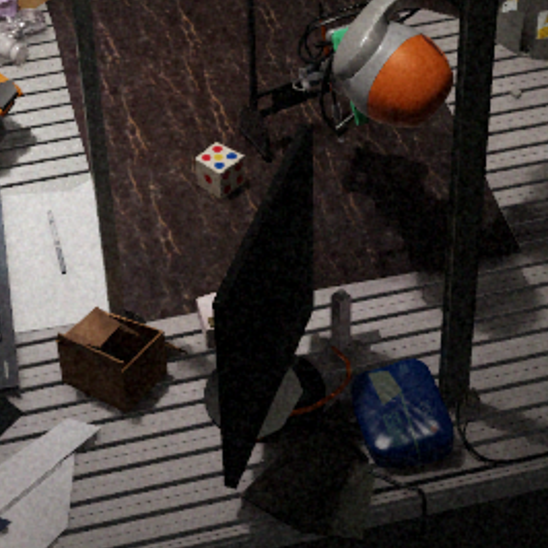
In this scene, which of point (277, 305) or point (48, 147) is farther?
point (48, 147)

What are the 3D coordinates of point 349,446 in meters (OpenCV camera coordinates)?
(0.101, 0.230, 2.415)

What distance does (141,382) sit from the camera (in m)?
2.49

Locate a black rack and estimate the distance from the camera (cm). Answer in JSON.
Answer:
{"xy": [287, 97], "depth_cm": 285.6}

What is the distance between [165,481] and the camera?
2.41 meters

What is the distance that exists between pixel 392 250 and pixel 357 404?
352 millimetres

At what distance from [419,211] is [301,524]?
24.82 inches

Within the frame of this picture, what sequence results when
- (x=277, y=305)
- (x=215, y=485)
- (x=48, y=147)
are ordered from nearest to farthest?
(x=277, y=305), (x=215, y=485), (x=48, y=147)

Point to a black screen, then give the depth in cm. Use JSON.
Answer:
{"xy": [262, 318], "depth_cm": 219.8}

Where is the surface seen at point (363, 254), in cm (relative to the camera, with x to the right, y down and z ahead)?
(13.5, -3.0, 271.1)

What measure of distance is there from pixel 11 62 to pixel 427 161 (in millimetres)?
746

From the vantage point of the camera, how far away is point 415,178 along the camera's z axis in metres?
2.83

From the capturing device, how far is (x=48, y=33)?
3121mm

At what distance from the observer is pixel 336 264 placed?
2.70 metres

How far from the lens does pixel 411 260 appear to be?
8.856 feet

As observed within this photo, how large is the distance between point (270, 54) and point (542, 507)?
980 mm

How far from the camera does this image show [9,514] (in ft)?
7.77

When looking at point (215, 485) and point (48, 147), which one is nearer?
point (215, 485)

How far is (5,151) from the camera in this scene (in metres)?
2.90
